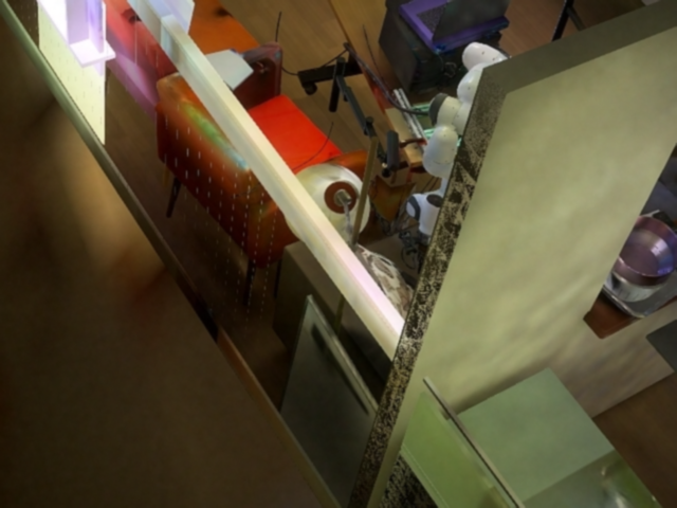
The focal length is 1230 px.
Is the spot at <324, 468> less than 2 m out from the lens?
Answer: No.
From this vantage point, how far off is the spot at <139, 73>? Roughly is fine.
Answer: Close to 5.2 m.
I need to know if the spot at <632, 338> is closer than 10 m to the camera.
Answer: Yes.
What's the distance to the spot at <140, 135> from the camera position? Roughly is fine.
Answer: Roughly 5.7 m.
What's the depth to the spot at <387, 50>? Roughly is fine.
Answer: About 5.1 m.
Tell me how far into the scene the spot at <311, 302> sits, measured from the camera. Roughly is fine.
Answer: 4.3 m or so.
